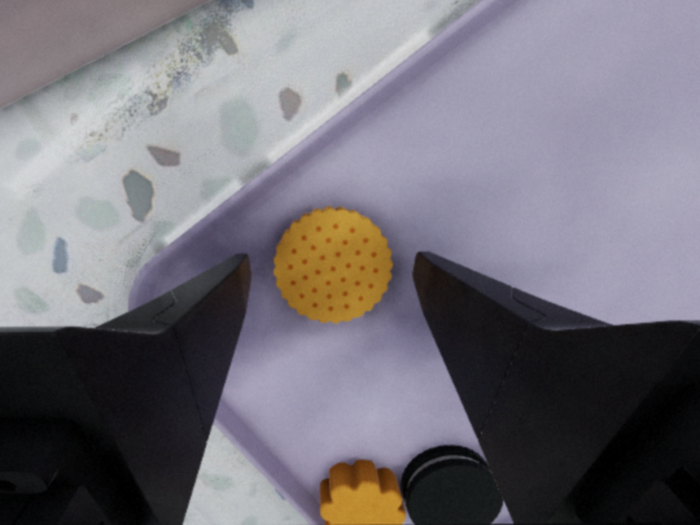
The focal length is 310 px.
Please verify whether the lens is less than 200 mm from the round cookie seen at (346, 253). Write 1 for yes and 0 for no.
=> 1
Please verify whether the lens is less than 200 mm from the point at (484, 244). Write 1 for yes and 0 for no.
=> 1
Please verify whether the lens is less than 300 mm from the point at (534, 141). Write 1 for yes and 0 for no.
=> 1
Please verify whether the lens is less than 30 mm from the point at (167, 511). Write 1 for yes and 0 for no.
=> 0
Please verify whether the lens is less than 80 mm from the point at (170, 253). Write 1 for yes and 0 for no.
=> 0
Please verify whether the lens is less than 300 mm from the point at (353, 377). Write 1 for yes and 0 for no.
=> 1
